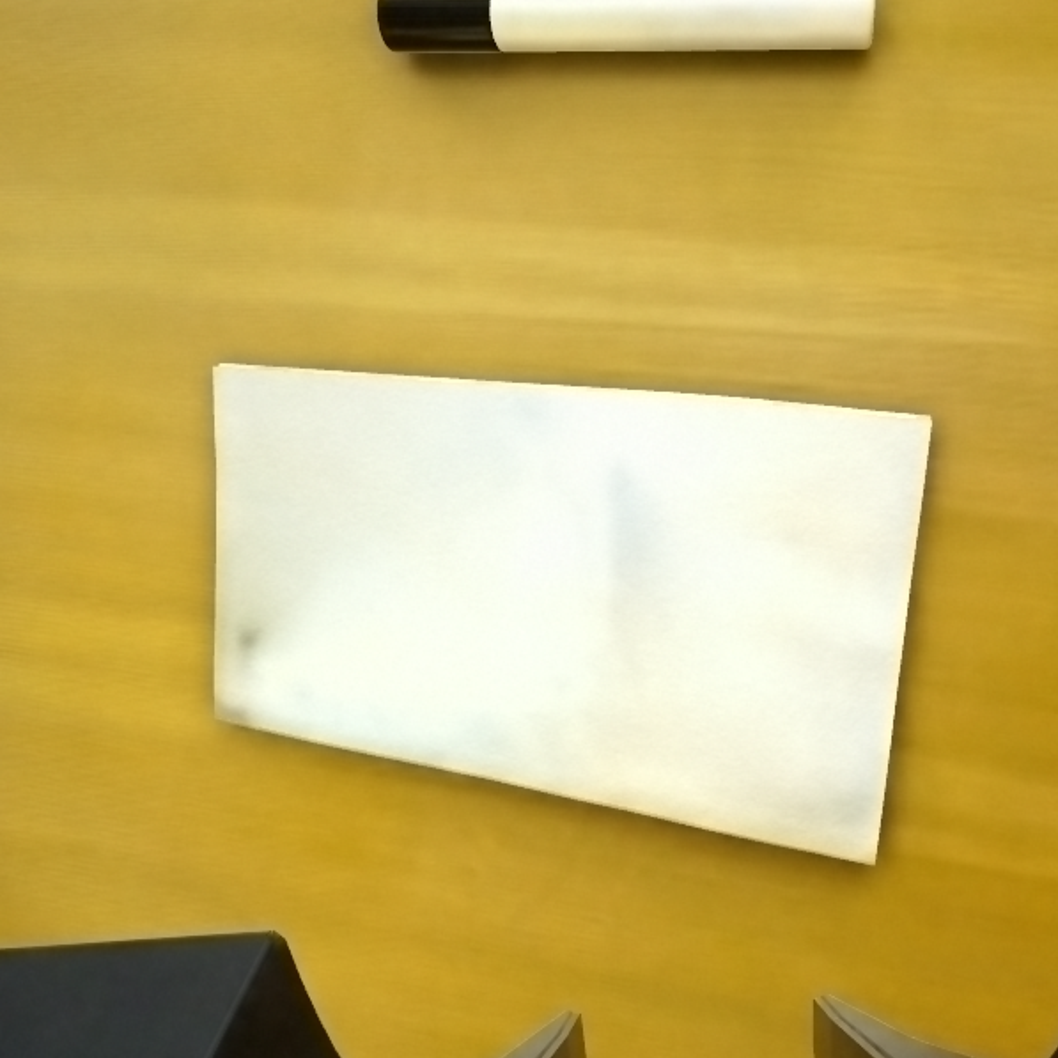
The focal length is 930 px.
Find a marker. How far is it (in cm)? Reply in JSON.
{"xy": [759, 20], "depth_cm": 25.1}
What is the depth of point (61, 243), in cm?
30.8
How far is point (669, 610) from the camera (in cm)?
25.2
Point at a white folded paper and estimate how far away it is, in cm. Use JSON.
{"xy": [677, 653], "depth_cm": 25.0}
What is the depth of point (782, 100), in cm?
26.5
